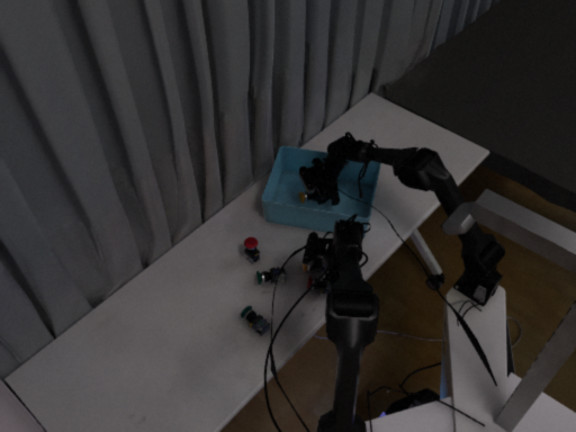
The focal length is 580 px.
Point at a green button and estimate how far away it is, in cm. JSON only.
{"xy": [261, 326], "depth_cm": 147.4}
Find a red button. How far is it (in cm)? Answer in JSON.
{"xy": [251, 242], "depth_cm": 159.0}
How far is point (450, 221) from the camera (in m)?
0.97
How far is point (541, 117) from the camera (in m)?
2.03
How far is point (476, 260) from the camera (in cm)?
140.7
